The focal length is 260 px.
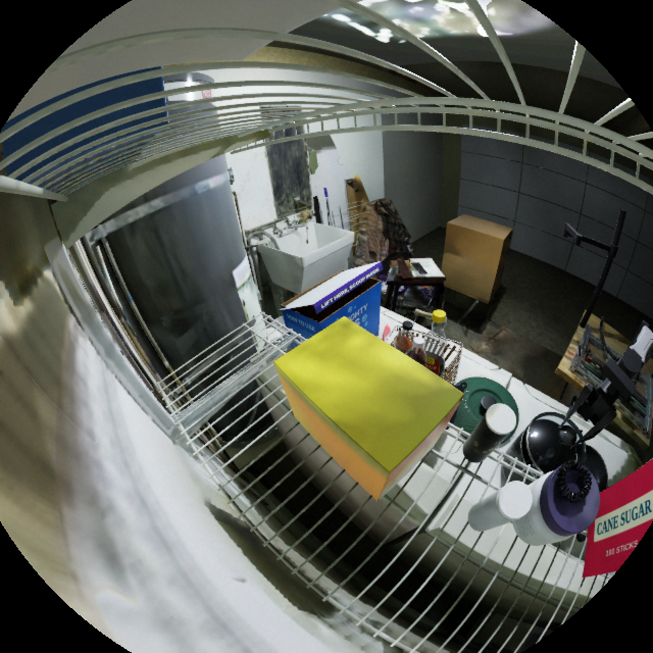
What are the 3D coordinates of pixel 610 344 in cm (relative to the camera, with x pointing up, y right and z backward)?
(-9.5, 151.0, -79.6)

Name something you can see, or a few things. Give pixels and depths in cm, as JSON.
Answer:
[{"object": "small white can", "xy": [498, 502], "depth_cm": 17.3}, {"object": "black can", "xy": [478, 445], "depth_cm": 26.0}, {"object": "large carton", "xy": [463, 270], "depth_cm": 186.8}, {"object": "stool", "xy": [388, 297], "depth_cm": 208.0}]

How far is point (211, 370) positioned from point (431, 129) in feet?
3.041

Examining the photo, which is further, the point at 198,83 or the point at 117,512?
the point at 198,83

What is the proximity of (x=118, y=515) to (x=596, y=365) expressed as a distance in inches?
57.43

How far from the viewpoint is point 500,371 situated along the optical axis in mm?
806

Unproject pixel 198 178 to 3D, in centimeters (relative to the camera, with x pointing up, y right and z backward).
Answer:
(39.8, -34.3, -56.7)

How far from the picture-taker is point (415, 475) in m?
0.451

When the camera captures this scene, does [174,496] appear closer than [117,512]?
No

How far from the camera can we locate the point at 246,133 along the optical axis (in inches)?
10.37

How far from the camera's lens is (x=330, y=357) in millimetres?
289

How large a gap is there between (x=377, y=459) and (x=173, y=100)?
82.3 centimetres

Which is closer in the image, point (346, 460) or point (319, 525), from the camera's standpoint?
point (346, 460)

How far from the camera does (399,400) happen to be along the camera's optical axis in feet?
0.782

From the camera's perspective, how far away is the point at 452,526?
1.242ft

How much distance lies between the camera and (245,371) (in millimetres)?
463

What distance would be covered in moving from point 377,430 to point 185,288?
0.676m

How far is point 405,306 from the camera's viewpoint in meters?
2.272
